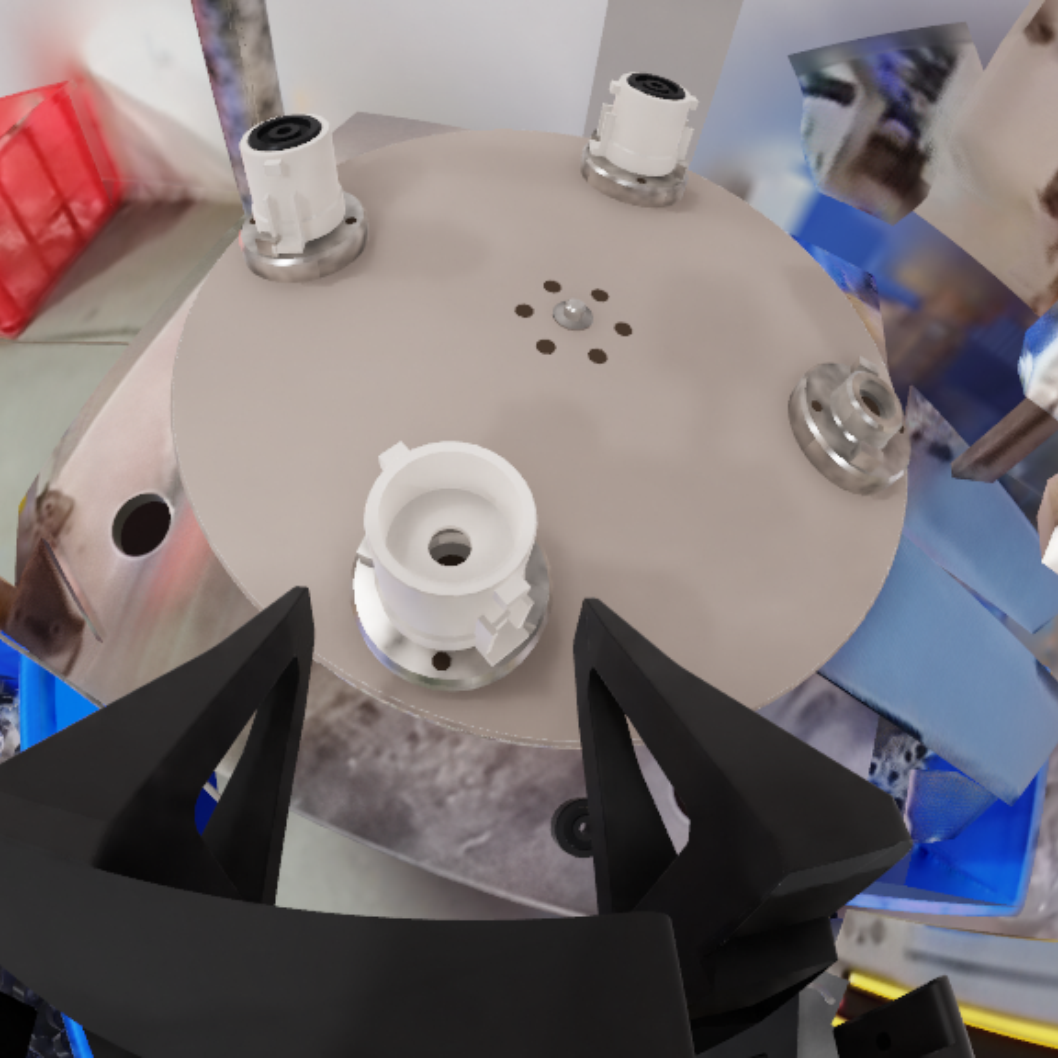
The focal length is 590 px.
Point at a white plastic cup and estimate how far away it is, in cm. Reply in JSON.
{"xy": [478, 478], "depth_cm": 13.1}
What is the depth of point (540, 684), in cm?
15.9
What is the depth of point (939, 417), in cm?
25.3
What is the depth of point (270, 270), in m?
0.213
